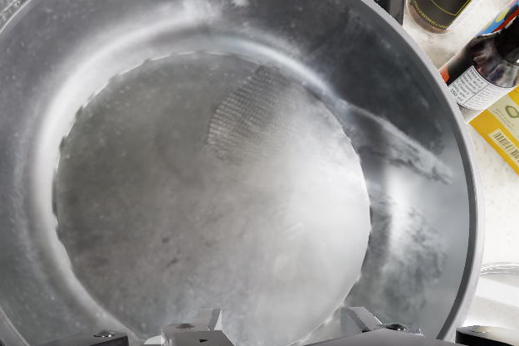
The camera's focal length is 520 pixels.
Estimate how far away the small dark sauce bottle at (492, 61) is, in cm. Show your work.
Actual span: about 4.8 cm
Endpoints: (474, 37), (513, 89)
Span in pixels = sqrt((513 - 474)^2 + (89 - 37)^2) = 65 px
Depth = focal length * actual span / span in pixels = 520 * 4.8 / 65 = 38.4 cm
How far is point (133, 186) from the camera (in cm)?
29.1
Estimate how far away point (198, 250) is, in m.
0.291
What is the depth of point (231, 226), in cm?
30.1
